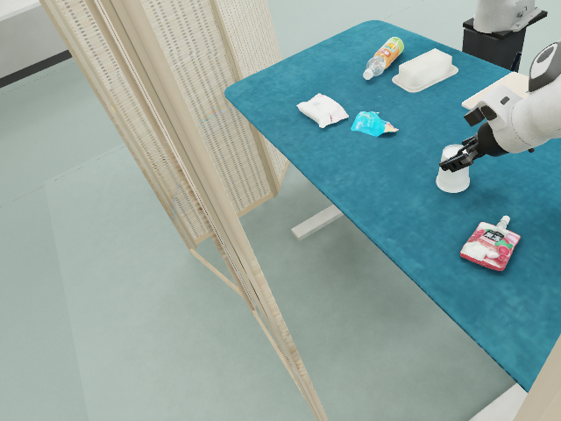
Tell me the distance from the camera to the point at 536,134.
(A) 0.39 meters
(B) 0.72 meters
(B) 0.72 meters
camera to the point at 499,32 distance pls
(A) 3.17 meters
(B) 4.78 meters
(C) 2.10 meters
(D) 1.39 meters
(D) 1.39 meters
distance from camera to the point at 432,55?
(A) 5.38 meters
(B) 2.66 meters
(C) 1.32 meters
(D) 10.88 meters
(C) 1.32 meters
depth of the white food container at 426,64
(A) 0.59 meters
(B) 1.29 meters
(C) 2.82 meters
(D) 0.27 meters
(B) 1.29 meters
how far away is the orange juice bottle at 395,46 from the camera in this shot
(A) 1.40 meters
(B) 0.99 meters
(A) 1.40 meters
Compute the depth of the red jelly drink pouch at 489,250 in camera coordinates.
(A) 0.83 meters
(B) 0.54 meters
(A) 0.83 meters
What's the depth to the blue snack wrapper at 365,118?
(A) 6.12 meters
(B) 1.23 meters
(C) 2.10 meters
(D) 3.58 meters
(B) 1.23 meters
